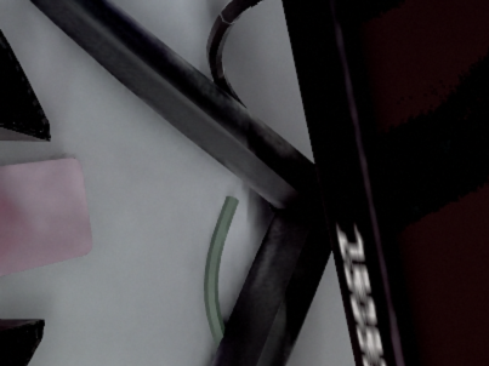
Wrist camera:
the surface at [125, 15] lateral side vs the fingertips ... right
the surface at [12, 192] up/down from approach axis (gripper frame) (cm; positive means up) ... 1
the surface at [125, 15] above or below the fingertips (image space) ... above
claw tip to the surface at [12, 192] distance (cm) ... 2
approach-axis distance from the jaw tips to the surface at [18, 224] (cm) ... 2
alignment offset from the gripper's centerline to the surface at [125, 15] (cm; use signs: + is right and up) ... (2, 6)
